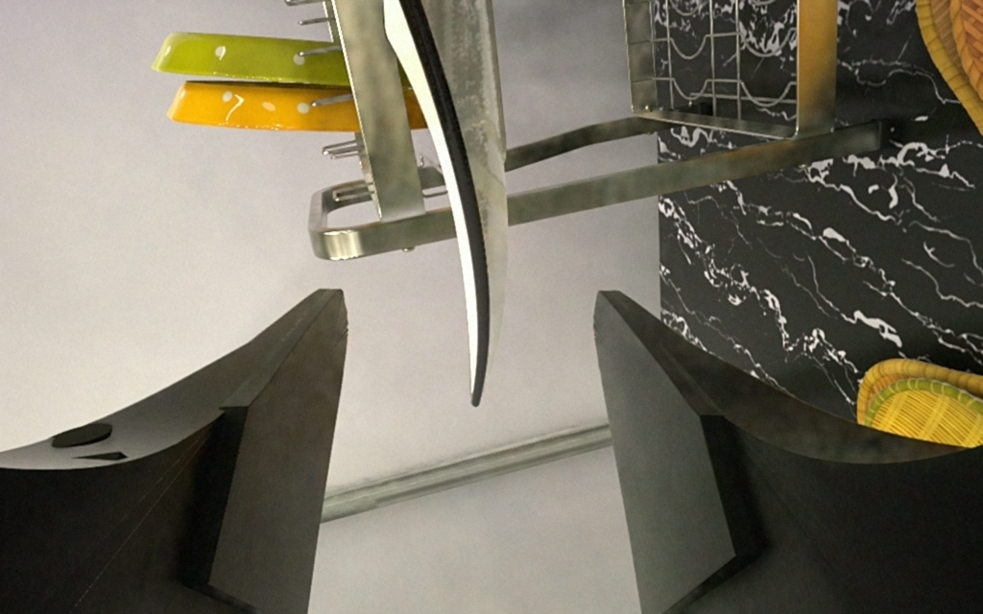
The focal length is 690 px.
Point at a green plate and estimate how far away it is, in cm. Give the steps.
Position in the image: (281, 52)
Endpoints: (251, 79), (254, 36)
Size in the image = √((254 - 251)² + (79 - 36)²) = 43 px
True size ≈ 2.8 cm
Depth = focal length × true size / size in the image = 690 × 2.8 / 43 = 44.9 cm
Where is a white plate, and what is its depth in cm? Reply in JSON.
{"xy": [443, 59], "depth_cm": 11.8}
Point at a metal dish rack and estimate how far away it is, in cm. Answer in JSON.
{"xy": [812, 117], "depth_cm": 47.6}
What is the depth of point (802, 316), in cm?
65.8
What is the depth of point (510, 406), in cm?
102.0
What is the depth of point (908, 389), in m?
0.484
